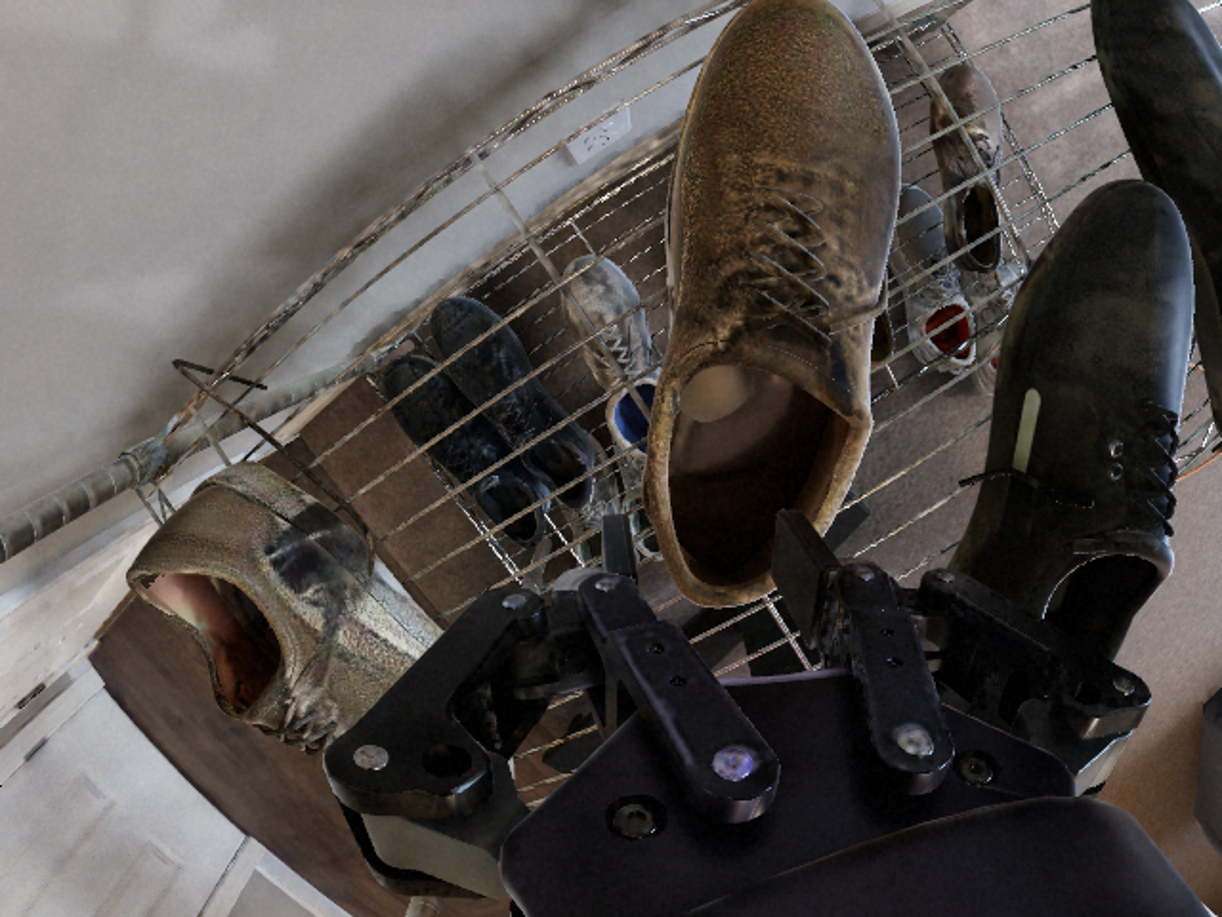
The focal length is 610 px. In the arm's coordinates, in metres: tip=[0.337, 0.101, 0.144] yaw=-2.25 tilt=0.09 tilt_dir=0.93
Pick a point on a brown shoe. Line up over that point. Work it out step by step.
Brown shoe: at (755, 140)
Spot straight below the gripper: (681, 439)
Offset right in the image ~ 0.025 m
Offset up in the image ~ 0.128 m
Image right, in the arm's axes = (cos(yaw), sin(yaw)) = (cos(-2.25), sin(-2.25)) = (-0.628, -0.778)
Image up, in the arm's axes = (-sin(yaw), cos(yaw)) = (0.778, -0.628)
Move = offset right * image right + offset up * image up = 0.025 * (-0.628, -0.778) + 0.128 * (0.778, -0.628) = (0.084, -0.100) m
Target = tip + move = (0.337, 0.101) + (0.084, -0.100) = (0.421, 0.001) m
Length of the move = sqrt(0.084**2 + (-0.100)**2) = 0.131 m
Already lined up (within 0.02 m)? 0.131 >= 0.02, so no
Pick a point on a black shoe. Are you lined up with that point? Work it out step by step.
Black shoe: at (1112, 373)
Spot straight below the gripper: (681, 439)
Offset right in the image ~ 0.208 m
Offset up in the image ~ 0.047 m
Image right, in the arm's axes = (cos(yaw), sin(yaw)) = (cos(-2.25), sin(-2.25)) = (-0.628, -0.778)
Image up, in the arm's axes = (-sin(yaw), cos(yaw)) = (0.778, -0.628)
Move = offset right * image right + offset up * image up = 0.208 * (-0.628, -0.778) + 0.047 * (0.778, -0.628) = (-0.094, -0.191) m
Target = tip + move = (0.337, 0.101) + (-0.094, -0.191) = (0.243, -0.090) m
Length of the move = sqrt((-0.094)**2 + (-0.191)**2) = 0.213 m
Lined up (within 0.02 m)? 0.213 >= 0.02, so no
